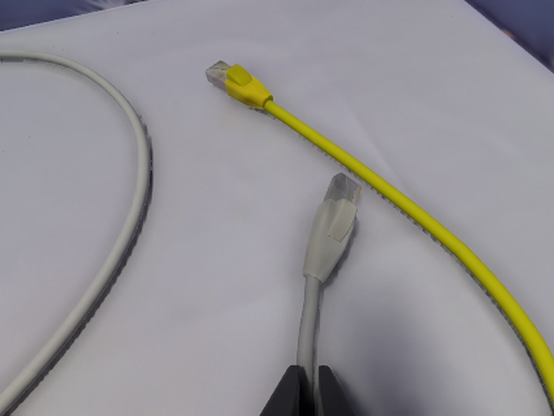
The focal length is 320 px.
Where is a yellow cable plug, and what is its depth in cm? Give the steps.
Pixel: (226, 77)
Opposite edges: (231, 97), (248, 72)
Size in pixels = sqrt((248 - 231)**2 + (97 - 72)**2) = 30 px
Real size ~ 1.6 cm
Distance = focal length * real size / size in pixels = 320 * 1.6 / 30 = 17.1 cm
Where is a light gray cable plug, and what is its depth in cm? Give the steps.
Pixel: (341, 194)
Opposite edges: (312, 221), (350, 235)
Size in pixels = sqrt((350 - 312)**2 + (235 - 221)**2) = 40 px
Real size ~ 1.5 cm
Distance = focal length * real size / size in pixels = 320 * 1.5 / 40 = 12.0 cm
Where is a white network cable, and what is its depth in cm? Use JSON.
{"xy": [20, 381], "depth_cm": 9.8}
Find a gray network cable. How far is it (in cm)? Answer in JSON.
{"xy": [306, 367], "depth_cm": 9.9}
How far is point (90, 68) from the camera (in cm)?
17.9
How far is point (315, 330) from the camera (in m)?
0.108
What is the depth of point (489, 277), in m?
0.114
